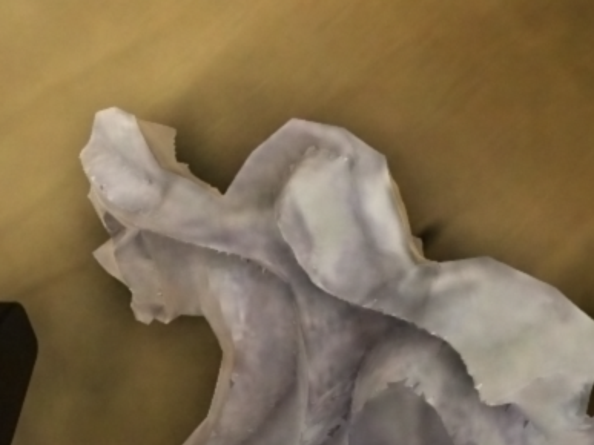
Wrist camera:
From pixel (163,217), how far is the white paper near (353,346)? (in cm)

3.3 centimeters.

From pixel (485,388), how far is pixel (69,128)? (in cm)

9.5 centimeters.

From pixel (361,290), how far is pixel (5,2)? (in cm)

9.7 centimeters.

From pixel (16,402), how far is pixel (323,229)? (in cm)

5.0 centimeters.

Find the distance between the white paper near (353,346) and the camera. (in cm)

9.9 centimeters.

